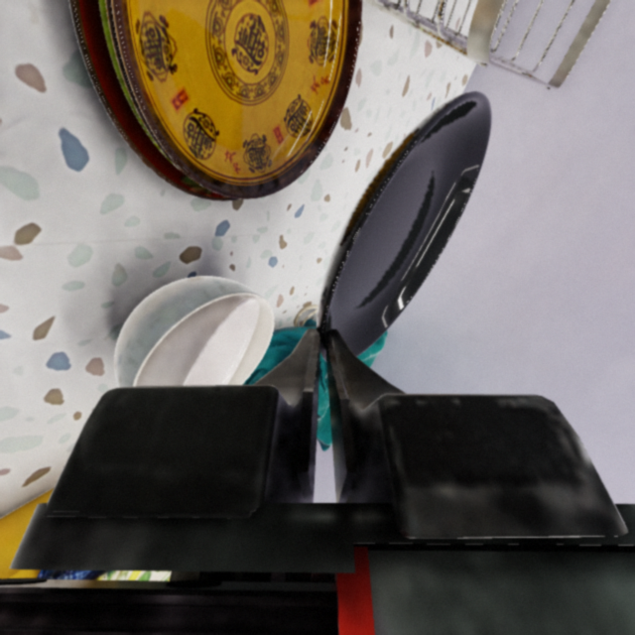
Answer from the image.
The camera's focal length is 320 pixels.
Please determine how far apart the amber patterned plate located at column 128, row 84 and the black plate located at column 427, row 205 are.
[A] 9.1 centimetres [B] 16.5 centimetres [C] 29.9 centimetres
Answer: [B] 16.5 centimetres
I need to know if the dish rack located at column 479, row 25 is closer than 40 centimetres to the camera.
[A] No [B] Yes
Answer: [B] Yes
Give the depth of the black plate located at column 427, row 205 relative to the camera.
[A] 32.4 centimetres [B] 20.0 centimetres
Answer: [B] 20.0 centimetres
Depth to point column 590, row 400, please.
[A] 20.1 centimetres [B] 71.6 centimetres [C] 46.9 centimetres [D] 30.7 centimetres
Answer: [C] 46.9 centimetres
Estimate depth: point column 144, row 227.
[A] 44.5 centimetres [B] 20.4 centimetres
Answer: [B] 20.4 centimetres
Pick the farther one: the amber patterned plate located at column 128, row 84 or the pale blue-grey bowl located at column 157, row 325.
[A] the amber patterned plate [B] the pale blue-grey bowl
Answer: [B] the pale blue-grey bowl
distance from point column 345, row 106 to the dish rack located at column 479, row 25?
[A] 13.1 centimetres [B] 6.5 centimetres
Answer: [A] 13.1 centimetres
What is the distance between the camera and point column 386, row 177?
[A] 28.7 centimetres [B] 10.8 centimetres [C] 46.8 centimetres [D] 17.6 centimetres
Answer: [B] 10.8 centimetres
